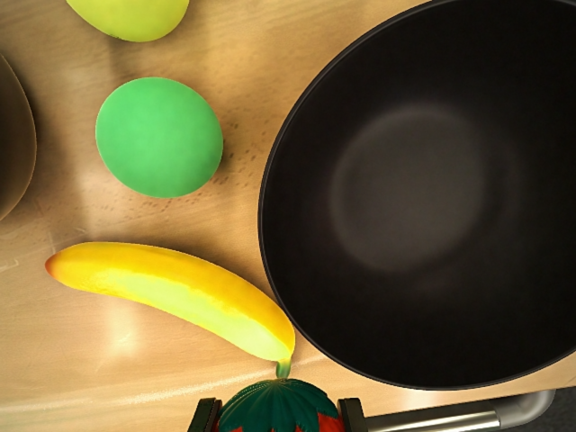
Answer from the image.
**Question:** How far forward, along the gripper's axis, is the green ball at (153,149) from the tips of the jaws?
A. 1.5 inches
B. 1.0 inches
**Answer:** A.

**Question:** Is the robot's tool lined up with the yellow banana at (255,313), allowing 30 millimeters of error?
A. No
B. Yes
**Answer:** B.

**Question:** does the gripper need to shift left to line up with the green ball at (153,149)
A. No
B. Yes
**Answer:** B.

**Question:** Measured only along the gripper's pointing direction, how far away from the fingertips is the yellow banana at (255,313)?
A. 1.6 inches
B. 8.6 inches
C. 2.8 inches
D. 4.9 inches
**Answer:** C.

